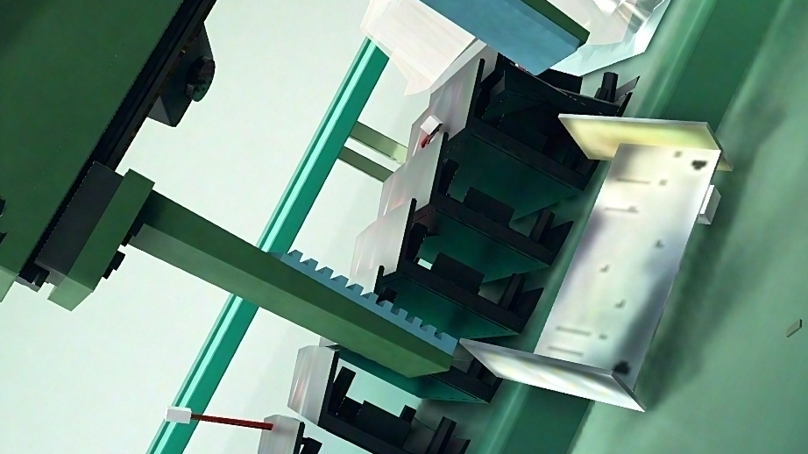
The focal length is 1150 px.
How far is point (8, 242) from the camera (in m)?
0.221
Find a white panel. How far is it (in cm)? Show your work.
Pixel: (596, 313)
Edges: (547, 388), (645, 118)
Size in pixels = √((645 − 547)² + (388 − 118)²) = 287 px
Actual size ≈ 7.3 cm
Distance from the camera = focal length × actual size ÷ size in pixels = 1150 × 7.3 ÷ 287 = 29.3 cm
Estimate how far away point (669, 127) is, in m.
0.289
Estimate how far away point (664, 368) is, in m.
0.275
